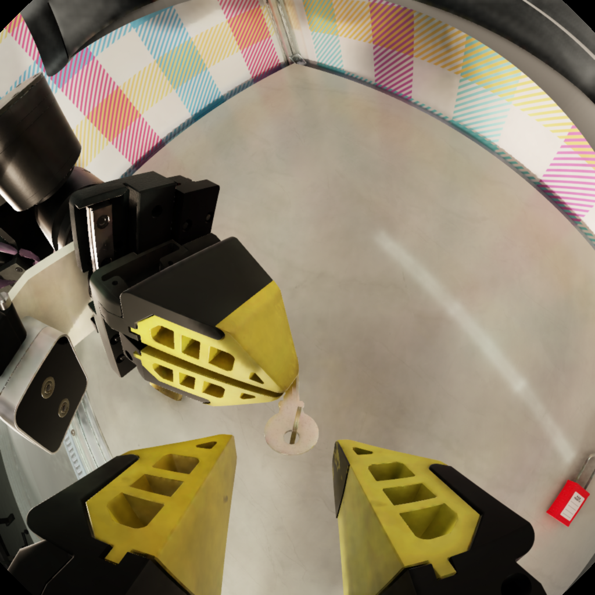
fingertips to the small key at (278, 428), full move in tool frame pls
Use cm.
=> That's 0.2cm left, 0.3cm up and 0.8cm forward.
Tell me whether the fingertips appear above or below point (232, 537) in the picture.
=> The fingertips appear above point (232, 537) in the picture.
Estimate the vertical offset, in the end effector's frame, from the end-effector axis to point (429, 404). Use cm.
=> It's 8.3cm down.
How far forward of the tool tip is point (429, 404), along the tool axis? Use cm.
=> Approximately 12.4cm.
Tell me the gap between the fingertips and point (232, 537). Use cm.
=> About 26.8cm.
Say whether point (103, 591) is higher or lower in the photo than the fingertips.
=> Point (103, 591) is lower in the photo.
